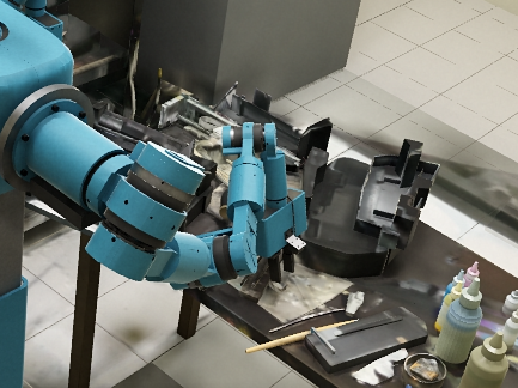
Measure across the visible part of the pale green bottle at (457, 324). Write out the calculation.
Actual size ≈ 6.4 cm
Edges: (445, 320), (477, 331)
Size in pixels = sqrt((477 - 445)^2 + (331 - 320)^2) = 34 px
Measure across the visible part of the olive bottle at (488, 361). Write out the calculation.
Actual size ≈ 7.3 cm
Edges: (470, 355), (508, 369)
Size in pixels = sqrt((508 - 470)^2 + (369 - 355)^2) = 40 px
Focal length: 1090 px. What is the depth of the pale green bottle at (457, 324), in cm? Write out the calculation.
Distance = focal length * actual size / size in pixels = 1090 * 6.4 / 34 = 205.2 cm
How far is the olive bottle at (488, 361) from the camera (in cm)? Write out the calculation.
Distance = focal length * actual size / size in pixels = 1090 * 7.3 / 40 = 198.9 cm
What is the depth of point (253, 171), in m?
1.982
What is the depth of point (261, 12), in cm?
390.7
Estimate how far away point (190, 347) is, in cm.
308.8
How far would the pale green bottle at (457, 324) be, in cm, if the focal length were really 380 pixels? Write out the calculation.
Distance = focal length * actual size / size in pixels = 380 * 6.4 / 34 = 71.5 cm
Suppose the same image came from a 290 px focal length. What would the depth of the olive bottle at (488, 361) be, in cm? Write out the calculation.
Distance = focal length * actual size / size in pixels = 290 * 7.3 / 40 = 52.9 cm
